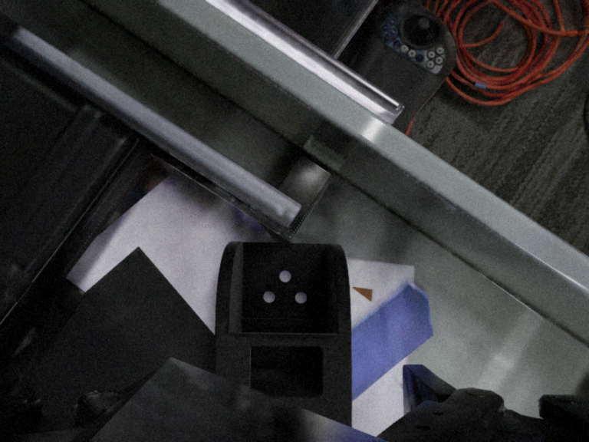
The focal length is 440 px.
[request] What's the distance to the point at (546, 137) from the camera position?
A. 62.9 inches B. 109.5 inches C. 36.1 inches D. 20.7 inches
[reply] C
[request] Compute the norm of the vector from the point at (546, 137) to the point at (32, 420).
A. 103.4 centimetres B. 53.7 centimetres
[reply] A
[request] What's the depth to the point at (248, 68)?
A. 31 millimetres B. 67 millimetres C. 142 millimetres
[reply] C
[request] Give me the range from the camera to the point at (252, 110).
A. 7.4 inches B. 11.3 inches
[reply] A
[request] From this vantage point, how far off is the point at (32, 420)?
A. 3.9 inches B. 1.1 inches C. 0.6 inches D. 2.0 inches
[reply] A
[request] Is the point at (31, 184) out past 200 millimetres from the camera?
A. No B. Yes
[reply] A
